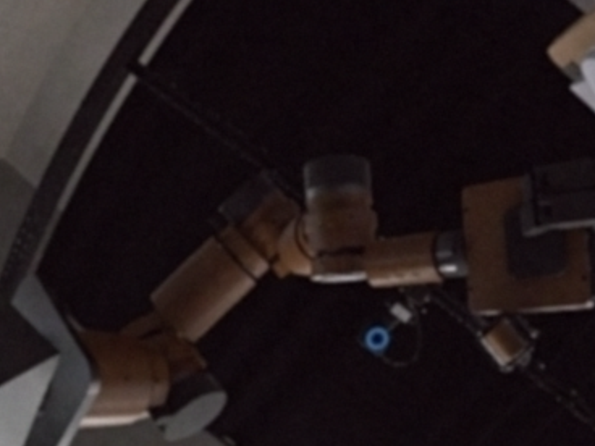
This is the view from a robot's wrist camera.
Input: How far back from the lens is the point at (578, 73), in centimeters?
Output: 47.7 cm
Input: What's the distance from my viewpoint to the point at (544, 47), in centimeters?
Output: 133.4 cm
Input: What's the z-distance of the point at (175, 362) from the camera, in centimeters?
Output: 71.6 cm
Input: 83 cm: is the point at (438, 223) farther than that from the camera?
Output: yes
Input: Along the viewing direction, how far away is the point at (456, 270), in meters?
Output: 0.461 m
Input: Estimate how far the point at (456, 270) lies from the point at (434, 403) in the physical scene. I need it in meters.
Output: 1.174 m
